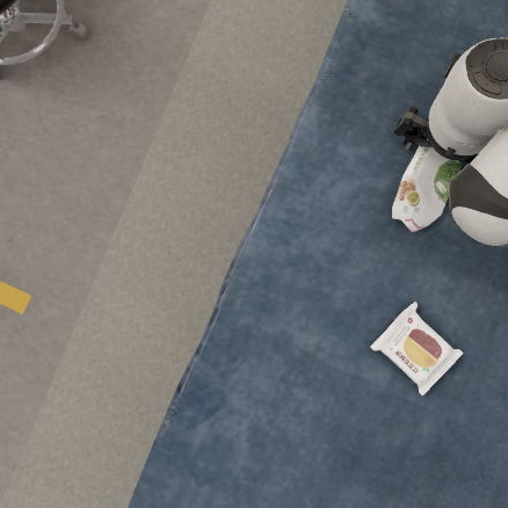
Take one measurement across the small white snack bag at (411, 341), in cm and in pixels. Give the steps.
True span ≈ 9.9 cm
Opposite edges: (392, 323), (445, 373)
Span in pixels = √((445 − 392)² + (373 − 323)²) = 73 px
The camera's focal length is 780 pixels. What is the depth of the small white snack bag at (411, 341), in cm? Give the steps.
Distance = focal length × true span / span in pixels = 780 × 9.9 / 73 = 105.8 cm
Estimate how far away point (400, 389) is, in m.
1.088
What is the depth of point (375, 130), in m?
1.146
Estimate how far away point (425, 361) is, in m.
1.071
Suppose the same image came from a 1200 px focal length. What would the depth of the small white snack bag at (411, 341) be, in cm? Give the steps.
Distance = focal length × true span / span in pixels = 1200 × 9.9 / 73 = 162.7 cm
